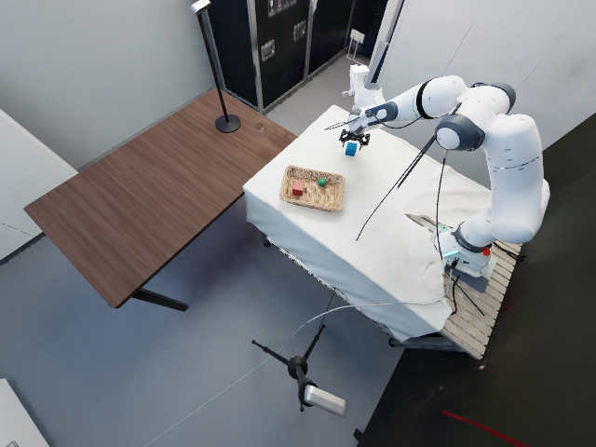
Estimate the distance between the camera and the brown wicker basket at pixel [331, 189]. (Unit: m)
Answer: 1.16 m
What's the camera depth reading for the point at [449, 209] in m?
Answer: 1.13 m
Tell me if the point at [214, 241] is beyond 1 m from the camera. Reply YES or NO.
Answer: YES
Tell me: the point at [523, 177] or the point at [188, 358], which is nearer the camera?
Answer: The point at [523, 177]
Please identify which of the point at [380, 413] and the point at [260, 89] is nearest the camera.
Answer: The point at [380, 413]
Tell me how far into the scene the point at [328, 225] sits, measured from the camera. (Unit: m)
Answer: 1.07 m
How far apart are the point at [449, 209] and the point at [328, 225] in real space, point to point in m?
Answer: 0.60 m
